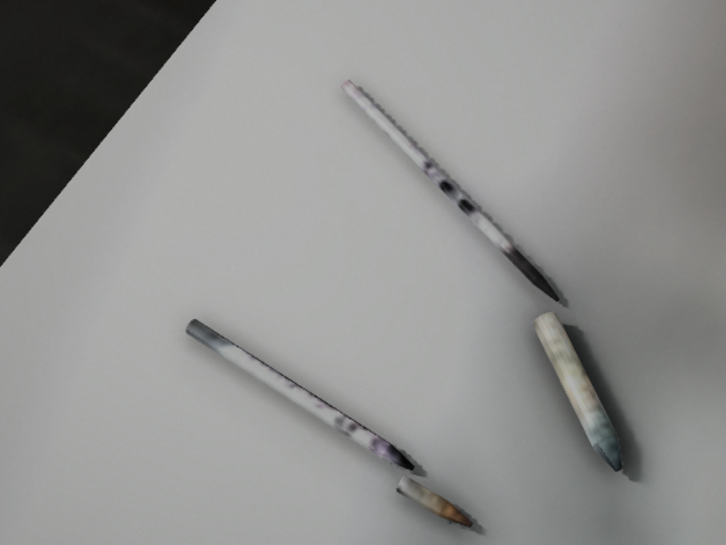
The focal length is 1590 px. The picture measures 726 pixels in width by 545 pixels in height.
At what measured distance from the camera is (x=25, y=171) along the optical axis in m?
2.00

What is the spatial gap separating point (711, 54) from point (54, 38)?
144.5 cm

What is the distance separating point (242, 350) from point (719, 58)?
277 mm

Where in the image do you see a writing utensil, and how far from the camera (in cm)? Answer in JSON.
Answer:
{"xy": [411, 492], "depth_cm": 68.0}

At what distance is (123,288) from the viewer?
738 mm

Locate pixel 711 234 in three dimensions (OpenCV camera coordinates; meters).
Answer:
(0.162, -0.018, 0.737)

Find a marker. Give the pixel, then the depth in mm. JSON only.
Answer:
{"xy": [550, 323], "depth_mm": 707}

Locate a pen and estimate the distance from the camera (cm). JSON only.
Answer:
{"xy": [285, 390], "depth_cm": 70.3}

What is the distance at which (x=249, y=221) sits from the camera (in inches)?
29.55

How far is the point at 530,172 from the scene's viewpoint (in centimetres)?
75.6

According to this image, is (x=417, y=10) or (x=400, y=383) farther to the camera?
(x=417, y=10)

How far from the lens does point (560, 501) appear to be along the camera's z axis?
68.3 cm

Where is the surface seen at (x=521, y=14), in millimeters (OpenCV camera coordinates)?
(79, -130, 796)

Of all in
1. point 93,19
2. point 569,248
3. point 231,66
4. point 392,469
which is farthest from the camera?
point 93,19

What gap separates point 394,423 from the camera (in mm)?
702

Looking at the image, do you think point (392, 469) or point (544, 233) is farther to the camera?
point (544, 233)

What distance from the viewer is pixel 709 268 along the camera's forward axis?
0.73 m

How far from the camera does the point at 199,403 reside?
71.1 cm

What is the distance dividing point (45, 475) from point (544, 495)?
0.22 metres

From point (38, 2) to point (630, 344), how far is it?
61.38 inches
